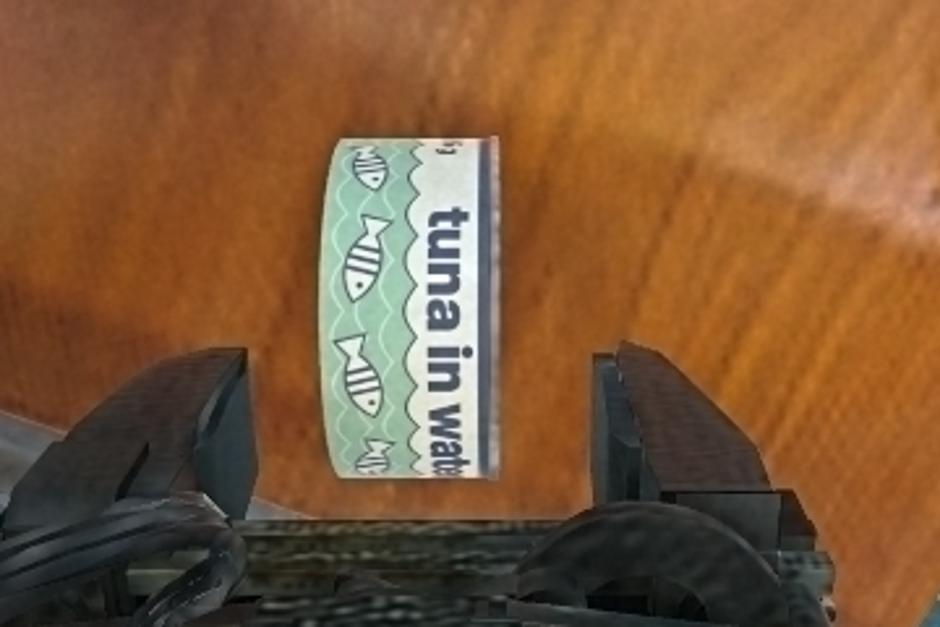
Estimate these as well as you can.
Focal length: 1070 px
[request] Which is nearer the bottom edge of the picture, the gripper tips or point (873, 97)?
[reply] the gripper tips
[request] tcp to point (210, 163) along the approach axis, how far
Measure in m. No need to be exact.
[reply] ~0.07 meters
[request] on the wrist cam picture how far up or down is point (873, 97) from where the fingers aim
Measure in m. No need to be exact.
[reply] 0.03 meters up
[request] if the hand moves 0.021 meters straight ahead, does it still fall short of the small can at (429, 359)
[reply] no
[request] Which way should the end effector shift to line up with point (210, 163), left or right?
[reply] left
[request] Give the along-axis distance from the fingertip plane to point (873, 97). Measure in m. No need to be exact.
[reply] ~0.07 meters
